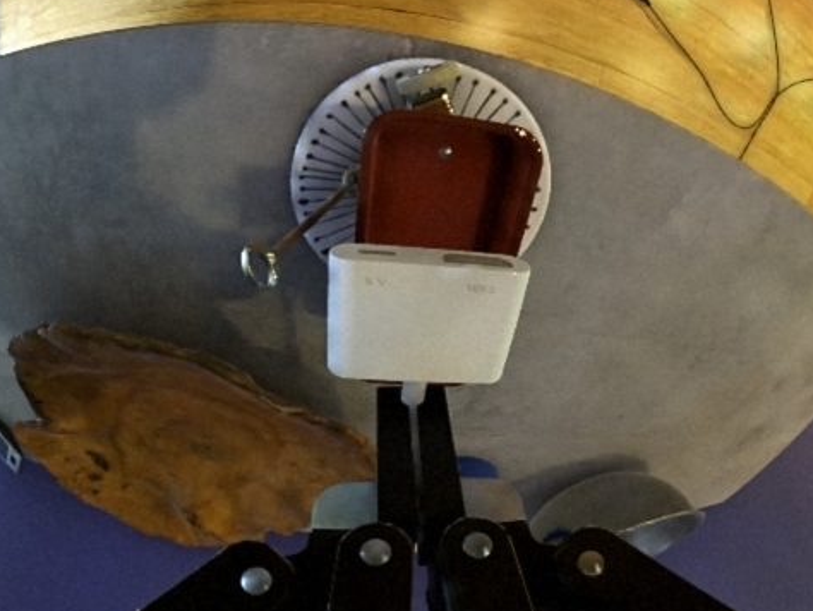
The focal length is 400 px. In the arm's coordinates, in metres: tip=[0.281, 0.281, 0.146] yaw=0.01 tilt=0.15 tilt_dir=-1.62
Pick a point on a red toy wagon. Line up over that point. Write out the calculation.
Red toy wagon: pixel (446, 167)
Where the gripper would land: (400, 283)
Error right in the picture ≈ 0.013 m
Error up in the picture ≈ 0.044 m
Picture right, in the arm's axes = (cos(yaw), sin(yaw)) = (cos(0.01), sin(0.01)) = (1.000, 0.010)
Picture up, in the arm's axes = (-sin(yaw), cos(yaw)) = (-0.010, 1.000)
Move = error right × picture right + error up × picture up = 0.013 × (1.000, 0.010) + 0.044 × (-0.010, 1.000) = (0.013, 0.044) m
Goal = tip + move = (0.281, 0.281) + (0.013, 0.044) = (0.294, 0.325) m
Length of the move = √(0.013² + 0.044²) = 0.046 m
Lined up before the move (within 0.02 m)? 0.046 ≥ 0.02, so no
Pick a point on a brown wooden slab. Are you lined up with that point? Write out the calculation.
Brown wooden slab: pixel (163, 440)
Where the gripper would land: (400, 283)
Error right in the picture ≈ -0.173 m
Error up in the picture ≈ -0.160 m
Picture right, in the arm's axes = (cos(yaw), sin(yaw)) = (cos(0.01), sin(0.01)) = (1.000, 0.010)
Picture up, in the arm's axes = (-sin(yaw), cos(yaw)) = (-0.010, 1.000)
Move = error right × picture right + error up × picture up = -0.173 × (1.000, 0.010) + (-0.160) × (-0.010, 1.000) = (-0.171, -0.162) m
Goal = tip + move = (0.281, 0.281) + (-0.171, -0.162) = (0.110, 0.119) m
Length of the move = √((-0.171)² + (-0.162)²) = 0.236 m
Lined up (within 0.02 m)? 0.236 ≥ 0.02, so no
